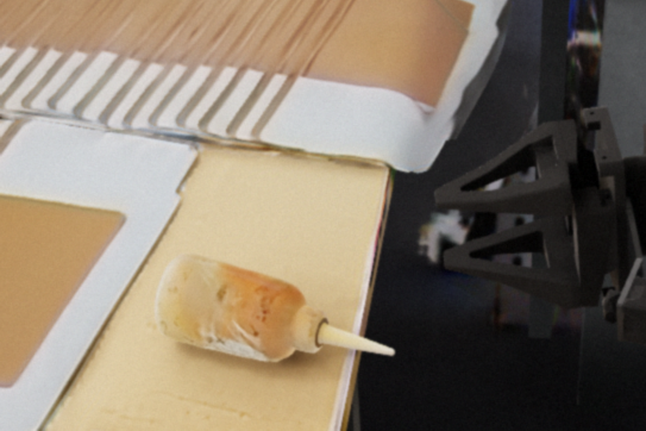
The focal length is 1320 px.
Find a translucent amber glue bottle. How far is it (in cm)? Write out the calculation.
Location: (265, 329)
Endpoints: (157, 289), (297, 328)
Span in pixels = sqrt((297 - 157)**2 + (328 - 289)**2) = 145 px
True span ~ 10.2 cm
Depth = focal length * true span / span in pixels = 1320 * 10.2 / 145 = 92.9 cm
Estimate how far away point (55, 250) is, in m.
1.033
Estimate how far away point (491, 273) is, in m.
0.751
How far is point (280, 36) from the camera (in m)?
1.294
